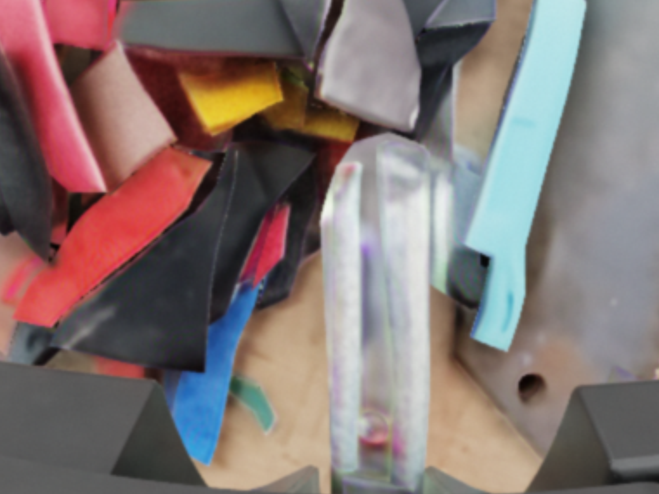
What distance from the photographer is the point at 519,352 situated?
22.0 cm

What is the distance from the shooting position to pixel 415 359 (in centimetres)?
14.9

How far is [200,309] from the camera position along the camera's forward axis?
0.688ft

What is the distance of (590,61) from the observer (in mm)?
212

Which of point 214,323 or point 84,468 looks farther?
point 214,323

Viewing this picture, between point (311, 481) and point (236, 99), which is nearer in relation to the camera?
point (311, 481)

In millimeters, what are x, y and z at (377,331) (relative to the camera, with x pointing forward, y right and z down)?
(155, 11, 20)

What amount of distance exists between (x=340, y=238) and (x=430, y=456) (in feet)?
0.35

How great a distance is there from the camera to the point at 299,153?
215 millimetres

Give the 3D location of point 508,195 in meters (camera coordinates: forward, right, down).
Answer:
(0.208, 0.058, -0.016)

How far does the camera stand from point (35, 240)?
0.20 metres

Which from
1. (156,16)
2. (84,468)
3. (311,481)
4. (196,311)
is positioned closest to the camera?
(84,468)

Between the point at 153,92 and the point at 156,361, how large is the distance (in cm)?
8.7

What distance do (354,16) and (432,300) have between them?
0.327 ft

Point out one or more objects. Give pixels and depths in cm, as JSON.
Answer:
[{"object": "silver utility knife", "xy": [366, 279], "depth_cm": 15.7}]

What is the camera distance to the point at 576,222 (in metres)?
0.22

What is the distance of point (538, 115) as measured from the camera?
0.21 metres
